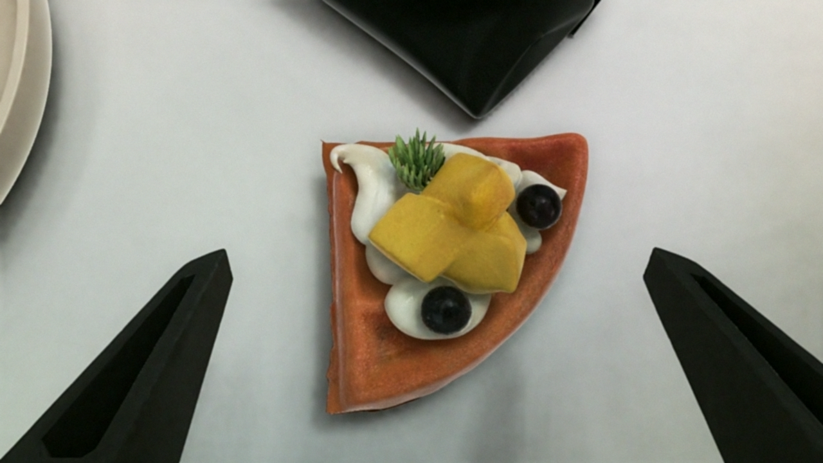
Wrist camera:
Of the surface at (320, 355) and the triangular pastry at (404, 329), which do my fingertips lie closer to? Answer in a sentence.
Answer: Between the triangular pastry and the surface at (320, 355), the end-of-arm tool is nearest to the triangular pastry.
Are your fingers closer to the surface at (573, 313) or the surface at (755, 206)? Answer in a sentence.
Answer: In the comparison of the surface at (573, 313) and the surface at (755, 206), the gripper's nearest is the surface at (573, 313).
